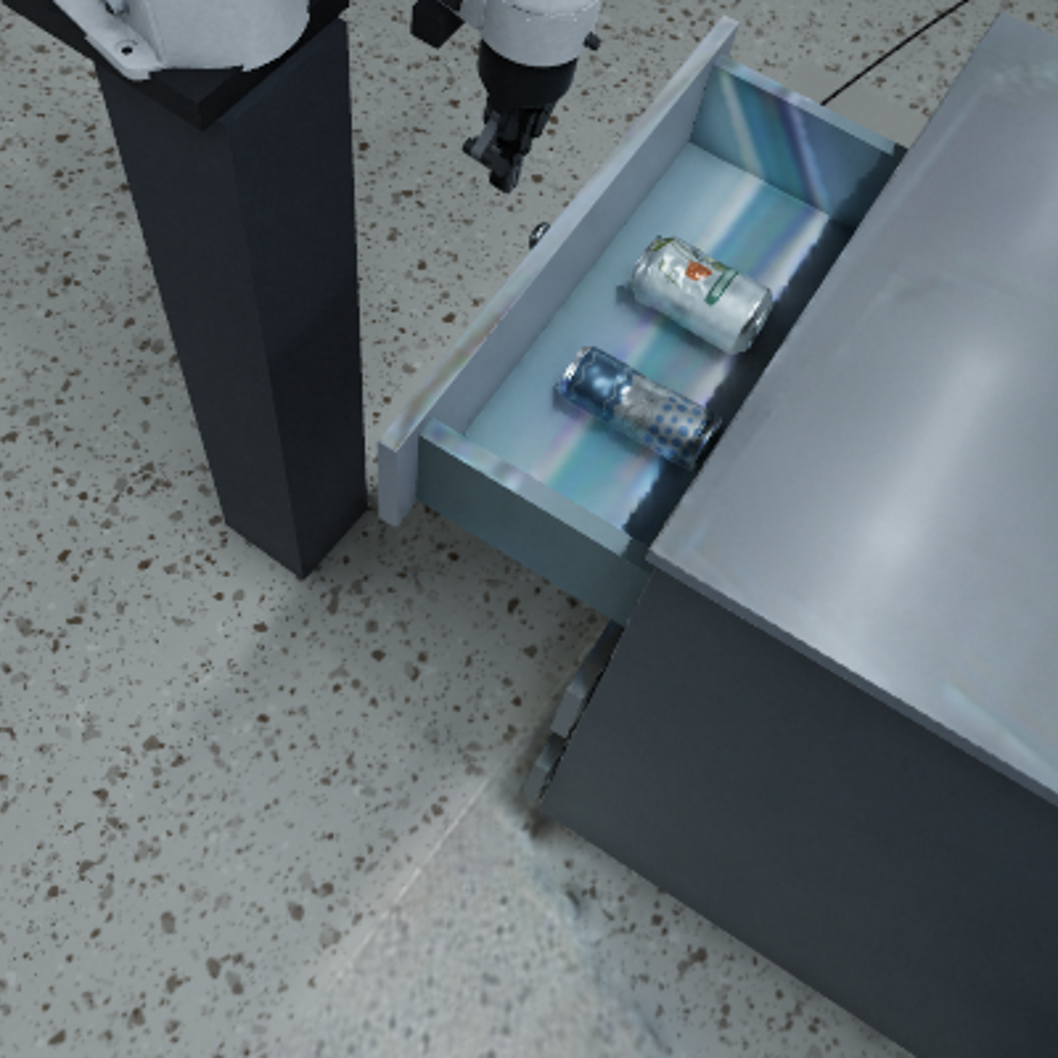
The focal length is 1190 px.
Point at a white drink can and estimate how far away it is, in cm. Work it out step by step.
Location: (696, 286)
Opposite edges: (640, 259), (761, 328)
Size in pixels = sqrt((761 - 640)**2 + (328 - 259)**2) = 139 px
True size ~ 12.3 cm
Distance from the camera = focal length * true size / size in pixels = 1190 * 12.3 / 139 = 105.3 cm
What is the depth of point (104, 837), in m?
1.470
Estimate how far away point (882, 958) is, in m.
1.150
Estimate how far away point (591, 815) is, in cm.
133.3
